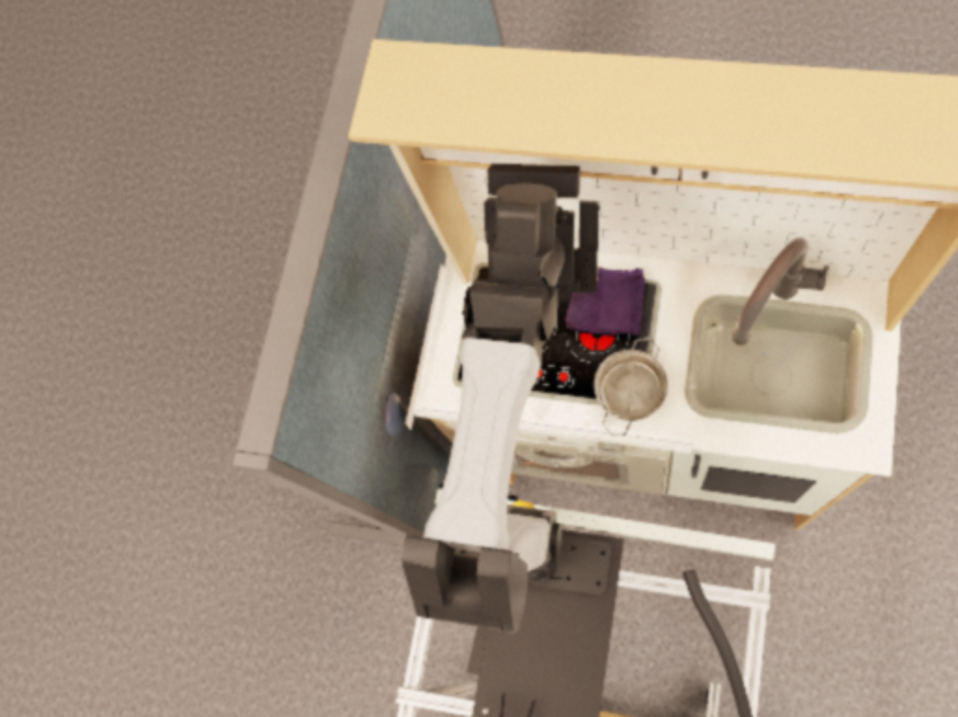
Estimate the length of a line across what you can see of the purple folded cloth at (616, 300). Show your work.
Physical size ≈ 10.3 cm
Edge pixels: (570, 299), (642, 302)
Size in pixels = sqrt((642 - 570)^2 + (302 - 299)^2) = 72 px
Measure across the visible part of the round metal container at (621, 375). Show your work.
Physical size ≈ 10.1 cm
Edge pixels: (595, 394), (666, 377)
Size in pixels = sqrt((666 - 595)^2 + (394 - 377)^2) = 73 px
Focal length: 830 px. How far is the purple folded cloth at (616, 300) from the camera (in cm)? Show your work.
Distance from the camera = focal length * physical size / size in pixels = 830 * 10.3 / 72 = 118.7 cm
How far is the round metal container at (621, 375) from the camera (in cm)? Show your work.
Distance from the camera = focal length * physical size / size in pixels = 830 * 10.1 / 73 = 114.8 cm
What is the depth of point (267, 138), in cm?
212.1
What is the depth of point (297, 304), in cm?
100.2
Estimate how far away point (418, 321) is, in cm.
142.4
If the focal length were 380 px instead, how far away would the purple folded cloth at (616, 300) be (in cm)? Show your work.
Distance from the camera = focal length * physical size / size in pixels = 380 * 10.3 / 72 = 54.4 cm
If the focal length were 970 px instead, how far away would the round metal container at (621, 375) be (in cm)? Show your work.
Distance from the camera = focal length * physical size / size in pixels = 970 * 10.1 / 73 = 134.2 cm
